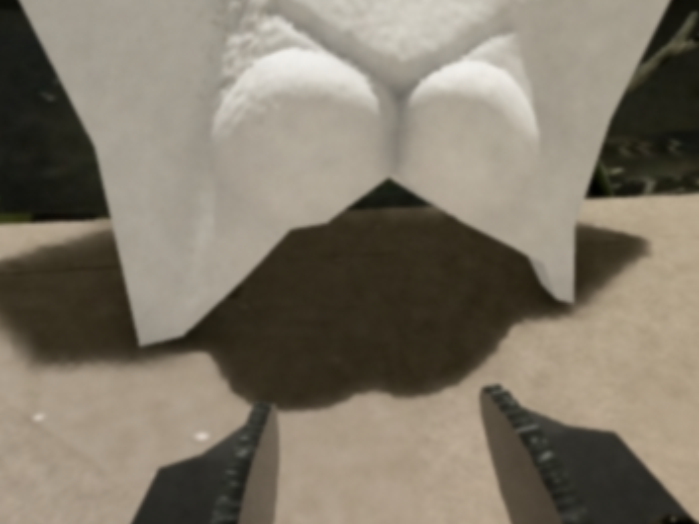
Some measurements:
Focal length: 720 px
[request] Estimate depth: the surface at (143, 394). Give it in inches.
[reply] 10.2
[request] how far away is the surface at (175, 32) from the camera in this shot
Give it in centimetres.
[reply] 25.3
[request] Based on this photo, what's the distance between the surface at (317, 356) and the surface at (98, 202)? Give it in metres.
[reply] 1.383
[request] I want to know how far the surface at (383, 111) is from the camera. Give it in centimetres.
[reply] 23.4
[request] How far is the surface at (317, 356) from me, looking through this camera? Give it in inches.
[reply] 11.0
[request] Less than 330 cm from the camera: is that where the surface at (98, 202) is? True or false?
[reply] True
